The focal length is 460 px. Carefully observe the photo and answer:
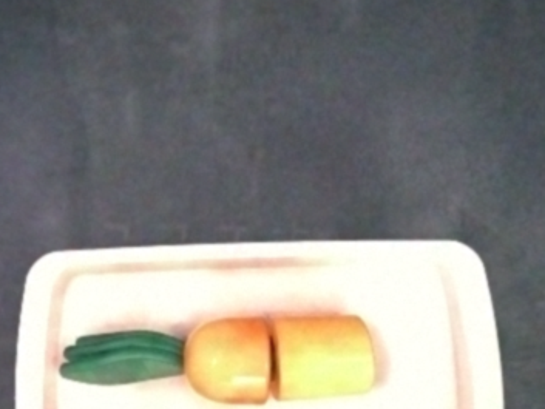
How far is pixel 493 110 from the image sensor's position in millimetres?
368

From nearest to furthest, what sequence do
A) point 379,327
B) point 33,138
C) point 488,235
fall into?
point 379,327 → point 33,138 → point 488,235

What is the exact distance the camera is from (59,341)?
20.9 cm

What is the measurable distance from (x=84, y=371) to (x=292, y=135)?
0.225 meters

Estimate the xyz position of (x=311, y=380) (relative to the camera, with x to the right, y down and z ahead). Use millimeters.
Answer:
(15, 72, 188)

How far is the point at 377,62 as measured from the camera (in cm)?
36.1

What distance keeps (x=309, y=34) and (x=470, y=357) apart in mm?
244

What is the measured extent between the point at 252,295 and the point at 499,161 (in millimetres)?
235

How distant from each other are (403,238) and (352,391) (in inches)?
6.93

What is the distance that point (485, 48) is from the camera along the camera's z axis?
371 millimetres

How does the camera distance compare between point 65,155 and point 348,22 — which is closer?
point 65,155

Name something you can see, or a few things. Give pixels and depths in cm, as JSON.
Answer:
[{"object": "carrot", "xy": [286, 355], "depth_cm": 18.7}]

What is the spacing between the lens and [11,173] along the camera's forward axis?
1.049 ft

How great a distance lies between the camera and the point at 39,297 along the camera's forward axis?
0.661ft

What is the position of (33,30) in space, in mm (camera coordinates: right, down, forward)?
(-179, -130, 331)

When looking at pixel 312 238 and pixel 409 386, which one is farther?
pixel 312 238

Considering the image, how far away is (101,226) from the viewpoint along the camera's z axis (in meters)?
0.325

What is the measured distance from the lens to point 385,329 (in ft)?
0.756
